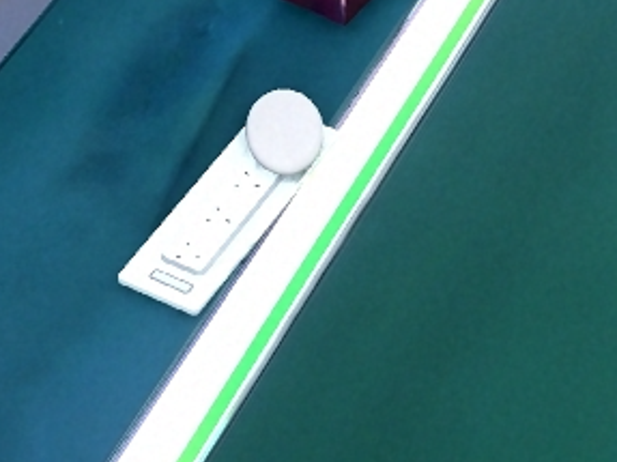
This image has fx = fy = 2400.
How far off is the spot at pixel (338, 437) from whoever took this picture? 1.37 m
Between the spot at pixel (308, 402) and the spot at pixel (95, 368), how far is it? 0.13 m
distance from camera to the spot at pixel (529, 428)? 1.38 m
Say the depth of the spot at pixel (555, 289). 1.46 m
